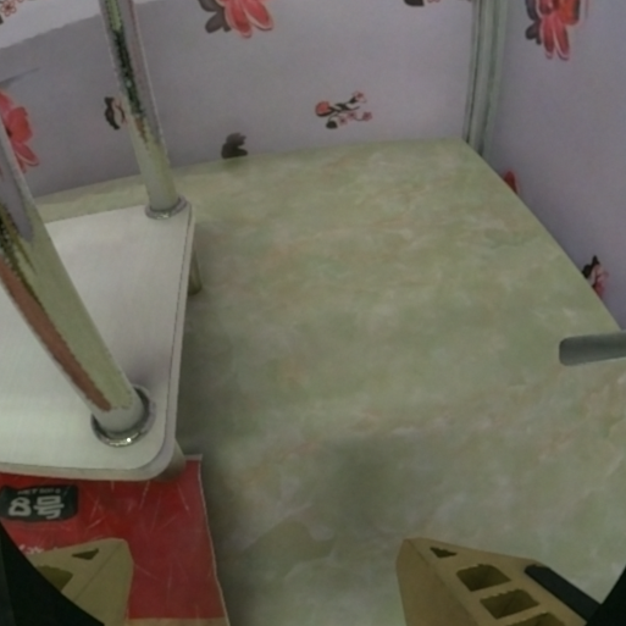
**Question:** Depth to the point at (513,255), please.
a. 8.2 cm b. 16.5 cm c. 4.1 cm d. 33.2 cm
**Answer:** d. 33.2 cm

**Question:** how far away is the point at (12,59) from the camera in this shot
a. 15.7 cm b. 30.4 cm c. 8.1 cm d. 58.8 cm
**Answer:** b. 30.4 cm

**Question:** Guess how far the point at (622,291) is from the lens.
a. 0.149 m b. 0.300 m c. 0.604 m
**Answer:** b. 0.300 m

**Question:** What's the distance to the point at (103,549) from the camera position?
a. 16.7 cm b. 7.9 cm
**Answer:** b. 7.9 cm

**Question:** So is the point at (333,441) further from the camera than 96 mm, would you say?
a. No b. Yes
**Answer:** b. Yes

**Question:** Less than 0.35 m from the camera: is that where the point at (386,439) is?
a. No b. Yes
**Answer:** b. Yes

